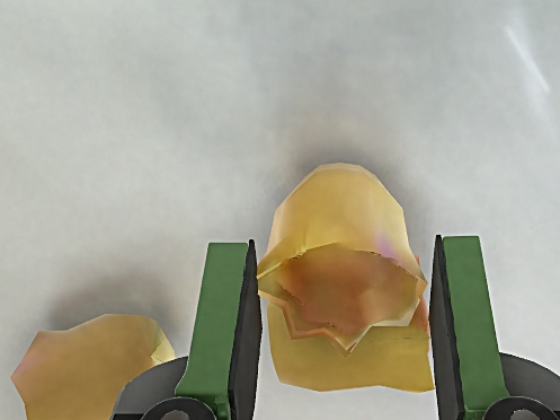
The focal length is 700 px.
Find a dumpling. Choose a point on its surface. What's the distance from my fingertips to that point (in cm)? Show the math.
Where the fingertips would meet: at (342, 285), depth ~ 14.6 cm
Dumpling: at (365, 276), depth ~ 13.9 cm
Ahead = object depth - fingertip depth = 13.9 - 14.6 = -0.7 cm
Right of the fingertips ~ 0.4 cm
Down from the fingertips ~ -0.3 cm
Distance = sqrt(ahead**2 + right**2 + down**2) = sqrt((-0.7)**2 + 0.4**2 + (-0.3)**2) = 0.9 cm
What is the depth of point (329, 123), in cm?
16.3
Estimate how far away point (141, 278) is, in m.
0.187
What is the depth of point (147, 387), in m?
0.113
